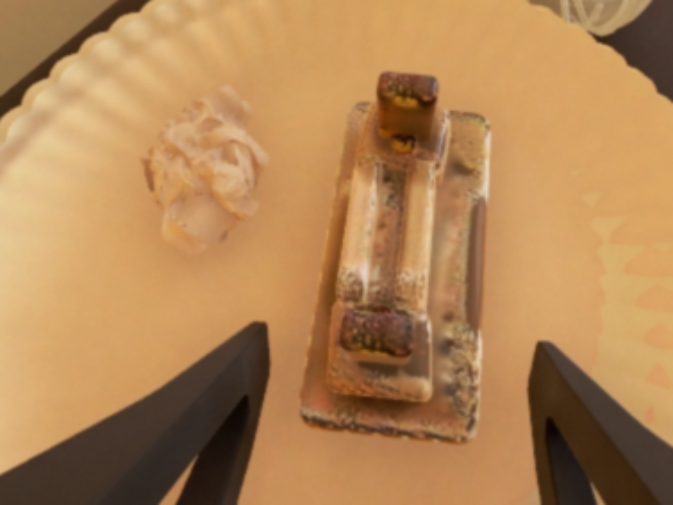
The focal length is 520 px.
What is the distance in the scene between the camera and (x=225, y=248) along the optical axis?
0.473 feet

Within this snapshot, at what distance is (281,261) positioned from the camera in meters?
0.14

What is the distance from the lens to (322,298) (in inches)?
4.57

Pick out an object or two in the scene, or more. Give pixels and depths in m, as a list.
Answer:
- crumpled tissue [193, 197]: 0.122 m
- fuse carrier [393, 172]: 0.114 m

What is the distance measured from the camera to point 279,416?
127 millimetres

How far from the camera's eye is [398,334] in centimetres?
8.2

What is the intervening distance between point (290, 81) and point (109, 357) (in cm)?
9.0

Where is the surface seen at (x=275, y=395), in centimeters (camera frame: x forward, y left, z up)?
(12.9, 1.3, -3.2)

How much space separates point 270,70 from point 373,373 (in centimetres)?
10.5

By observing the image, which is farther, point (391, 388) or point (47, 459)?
point (391, 388)

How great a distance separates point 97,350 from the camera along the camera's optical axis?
0.14m

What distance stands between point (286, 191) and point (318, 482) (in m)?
0.07

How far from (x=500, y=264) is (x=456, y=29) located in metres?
0.07

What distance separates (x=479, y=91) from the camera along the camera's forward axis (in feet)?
0.48

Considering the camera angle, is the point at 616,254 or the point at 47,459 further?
the point at 616,254

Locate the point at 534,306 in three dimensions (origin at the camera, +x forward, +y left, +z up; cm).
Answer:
(12.6, -4.9, -1.3)

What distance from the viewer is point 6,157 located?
0.476 feet

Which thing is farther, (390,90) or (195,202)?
(195,202)
